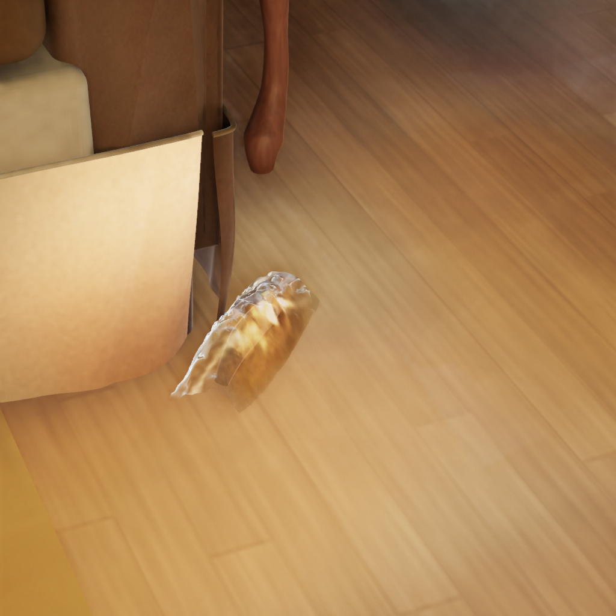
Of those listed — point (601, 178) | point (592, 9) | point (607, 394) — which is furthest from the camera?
point (592, 9)

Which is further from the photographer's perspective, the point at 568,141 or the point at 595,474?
the point at 568,141

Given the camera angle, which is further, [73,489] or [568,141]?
[568,141]

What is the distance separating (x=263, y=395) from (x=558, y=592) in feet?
1.18

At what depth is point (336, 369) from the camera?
165.8cm

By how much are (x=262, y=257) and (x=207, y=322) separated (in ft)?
0.42

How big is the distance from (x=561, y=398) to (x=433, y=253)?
27.1 centimetres

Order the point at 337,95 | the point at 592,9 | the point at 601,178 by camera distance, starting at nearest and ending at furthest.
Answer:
the point at 601,178
the point at 337,95
the point at 592,9

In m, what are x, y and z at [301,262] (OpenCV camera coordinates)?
(-0.007, -0.047, 1.813)

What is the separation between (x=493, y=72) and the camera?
2166 millimetres

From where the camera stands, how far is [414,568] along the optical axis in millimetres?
1430

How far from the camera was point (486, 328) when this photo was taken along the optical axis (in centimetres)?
171.1

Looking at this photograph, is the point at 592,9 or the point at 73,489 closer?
the point at 73,489

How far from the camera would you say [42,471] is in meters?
1.54

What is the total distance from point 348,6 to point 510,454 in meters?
0.95

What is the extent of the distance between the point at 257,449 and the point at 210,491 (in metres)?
0.07

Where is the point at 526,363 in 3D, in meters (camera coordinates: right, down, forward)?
(0.206, 0.053, 1.661)

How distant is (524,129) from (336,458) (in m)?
0.64

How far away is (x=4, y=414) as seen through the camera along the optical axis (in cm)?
160.7

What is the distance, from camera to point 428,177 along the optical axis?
76.98 inches

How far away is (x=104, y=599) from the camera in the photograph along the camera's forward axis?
1405 millimetres

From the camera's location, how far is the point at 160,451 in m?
1.56

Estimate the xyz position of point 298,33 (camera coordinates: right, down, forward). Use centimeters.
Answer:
(-1.2, -35.4, 226.7)
